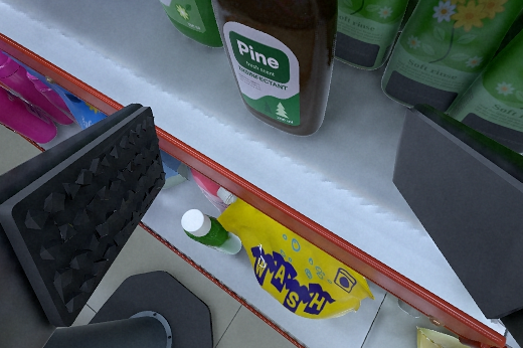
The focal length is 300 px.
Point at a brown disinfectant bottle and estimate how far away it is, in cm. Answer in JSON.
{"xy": [299, 6], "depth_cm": 13.4}
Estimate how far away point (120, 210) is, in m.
0.066
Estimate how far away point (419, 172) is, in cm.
7.7
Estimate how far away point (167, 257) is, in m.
1.242
